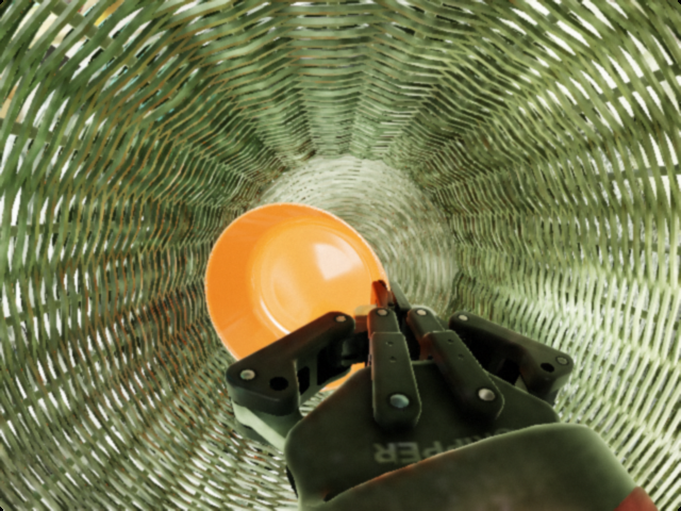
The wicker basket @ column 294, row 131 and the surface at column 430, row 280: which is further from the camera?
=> the surface at column 430, row 280
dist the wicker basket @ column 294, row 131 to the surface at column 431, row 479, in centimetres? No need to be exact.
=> 16 cm
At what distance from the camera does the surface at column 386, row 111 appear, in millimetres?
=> 127 mm
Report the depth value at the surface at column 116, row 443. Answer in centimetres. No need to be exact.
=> 8 cm
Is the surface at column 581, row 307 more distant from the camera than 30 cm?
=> no
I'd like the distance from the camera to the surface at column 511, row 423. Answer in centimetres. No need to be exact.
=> 6 cm
